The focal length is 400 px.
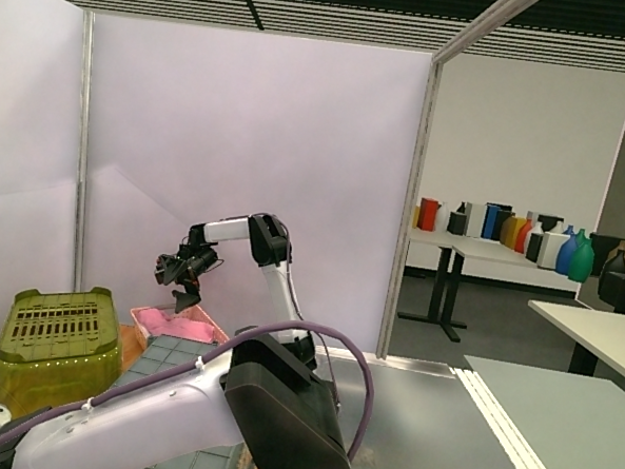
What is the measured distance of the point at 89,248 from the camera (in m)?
1.261

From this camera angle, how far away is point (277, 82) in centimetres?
116.0

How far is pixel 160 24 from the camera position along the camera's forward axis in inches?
44.34

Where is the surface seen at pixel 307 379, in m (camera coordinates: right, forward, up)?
(-0.006, 0.354, -0.126)

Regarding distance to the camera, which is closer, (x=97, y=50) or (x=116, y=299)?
(x=97, y=50)

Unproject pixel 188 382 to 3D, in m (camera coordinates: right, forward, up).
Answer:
(-0.097, 0.308, -0.114)

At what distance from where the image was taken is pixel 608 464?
1.069 meters

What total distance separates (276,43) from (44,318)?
3.128 feet

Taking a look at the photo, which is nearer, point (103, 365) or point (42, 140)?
point (103, 365)

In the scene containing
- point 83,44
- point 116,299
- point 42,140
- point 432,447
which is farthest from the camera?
point 116,299

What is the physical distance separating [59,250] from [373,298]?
99.7 centimetres

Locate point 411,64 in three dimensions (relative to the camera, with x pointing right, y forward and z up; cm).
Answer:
(28.3, 114.9, 49.1)

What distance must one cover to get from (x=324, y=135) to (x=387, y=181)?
0.238 meters

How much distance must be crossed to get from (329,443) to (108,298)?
3.118 feet

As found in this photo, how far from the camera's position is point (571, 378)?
148.5 centimetres

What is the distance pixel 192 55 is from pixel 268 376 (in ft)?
3.652

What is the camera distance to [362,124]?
46.66 inches

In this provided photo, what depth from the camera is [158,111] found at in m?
1.178

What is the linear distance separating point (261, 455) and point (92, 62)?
4.123 ft

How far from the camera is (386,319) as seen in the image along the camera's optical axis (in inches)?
50.38

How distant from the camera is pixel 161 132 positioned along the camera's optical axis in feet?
3.910

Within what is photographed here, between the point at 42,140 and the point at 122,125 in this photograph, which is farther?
the point at 122,125

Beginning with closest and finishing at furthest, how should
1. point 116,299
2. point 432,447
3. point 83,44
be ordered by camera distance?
point 432,447
point 83,44
point 116,299
